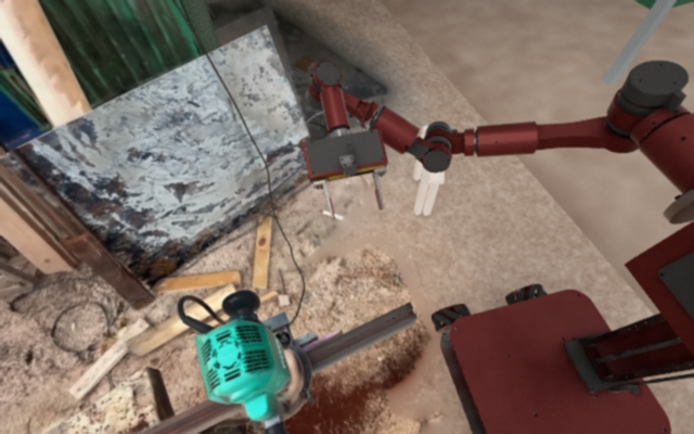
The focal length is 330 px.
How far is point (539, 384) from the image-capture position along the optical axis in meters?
1.18

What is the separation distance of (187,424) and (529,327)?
1.20m

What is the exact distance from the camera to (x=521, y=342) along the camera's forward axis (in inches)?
49.39

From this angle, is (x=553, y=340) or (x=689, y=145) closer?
(x=689, y=145)

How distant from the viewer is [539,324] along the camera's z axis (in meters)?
1.28

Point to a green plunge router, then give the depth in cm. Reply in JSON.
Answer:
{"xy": [257, 360], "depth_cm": 45.3}

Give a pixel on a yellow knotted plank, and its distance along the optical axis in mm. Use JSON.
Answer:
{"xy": [260, 250], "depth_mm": 1875}

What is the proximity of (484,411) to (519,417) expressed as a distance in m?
0.12

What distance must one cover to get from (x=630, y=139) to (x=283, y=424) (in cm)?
84.6

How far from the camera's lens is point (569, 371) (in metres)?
1.20

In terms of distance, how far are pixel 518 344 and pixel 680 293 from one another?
2.563ft

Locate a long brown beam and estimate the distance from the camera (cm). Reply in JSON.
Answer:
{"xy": [378, 329], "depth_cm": 73.7}

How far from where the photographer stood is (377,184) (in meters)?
0.66

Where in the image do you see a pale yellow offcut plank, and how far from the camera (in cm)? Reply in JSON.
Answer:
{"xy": [154, 341], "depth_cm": 162.1}

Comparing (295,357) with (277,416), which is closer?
(277,416)

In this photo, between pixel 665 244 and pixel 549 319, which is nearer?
pixel 665 244

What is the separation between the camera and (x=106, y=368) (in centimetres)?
156.1

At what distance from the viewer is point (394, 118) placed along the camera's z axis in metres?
0.73

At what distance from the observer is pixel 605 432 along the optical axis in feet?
3.59

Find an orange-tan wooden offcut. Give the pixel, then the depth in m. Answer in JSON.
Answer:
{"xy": [197, 281], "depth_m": 1.775}

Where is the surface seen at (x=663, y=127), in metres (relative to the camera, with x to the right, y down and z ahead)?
(0.553, -0.157, 0.579)

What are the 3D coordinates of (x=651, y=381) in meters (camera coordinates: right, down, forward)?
(0.957, 0.517, 1.040)
